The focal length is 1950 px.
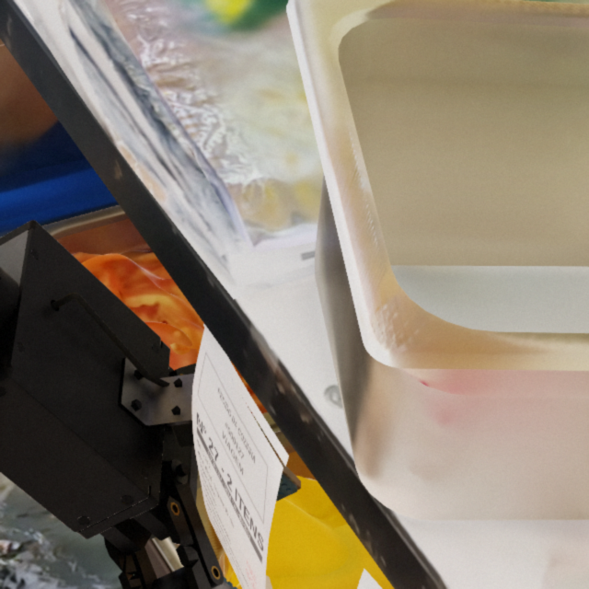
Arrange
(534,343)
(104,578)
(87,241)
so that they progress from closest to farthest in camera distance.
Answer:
1. (534,343)
2. (87,241)
3. (104,578)

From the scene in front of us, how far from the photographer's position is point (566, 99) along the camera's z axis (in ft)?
2.33

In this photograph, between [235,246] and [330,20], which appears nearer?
[330,20]

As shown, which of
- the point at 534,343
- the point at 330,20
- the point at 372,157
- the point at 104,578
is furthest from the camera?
the point at 104,578

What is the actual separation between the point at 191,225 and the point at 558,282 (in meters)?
0.14

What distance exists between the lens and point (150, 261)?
3.641ft

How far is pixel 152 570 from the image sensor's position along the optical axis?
83.9 cm

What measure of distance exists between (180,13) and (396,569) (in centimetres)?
27.1

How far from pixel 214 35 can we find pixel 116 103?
0.06 m

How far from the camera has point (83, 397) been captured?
2.585ft

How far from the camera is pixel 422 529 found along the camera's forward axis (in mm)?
644

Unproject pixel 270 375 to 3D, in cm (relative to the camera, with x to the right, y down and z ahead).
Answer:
(-0.9, 2.9, 70.3)

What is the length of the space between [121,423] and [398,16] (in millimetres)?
225

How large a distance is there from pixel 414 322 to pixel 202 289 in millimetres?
185

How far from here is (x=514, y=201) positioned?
0.73 m

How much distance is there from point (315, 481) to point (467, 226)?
0.840 feet

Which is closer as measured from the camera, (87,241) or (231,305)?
(231,305)

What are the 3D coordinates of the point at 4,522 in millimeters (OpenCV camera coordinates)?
(-180, 141, 1207)

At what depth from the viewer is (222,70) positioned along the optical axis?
0.79 meters

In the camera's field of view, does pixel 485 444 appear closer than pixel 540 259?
Yes

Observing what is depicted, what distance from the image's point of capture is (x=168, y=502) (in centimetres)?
81.4

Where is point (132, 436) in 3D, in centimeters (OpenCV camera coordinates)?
(-6.7, 5.9, 80.7)

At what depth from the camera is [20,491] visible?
48.27 inches
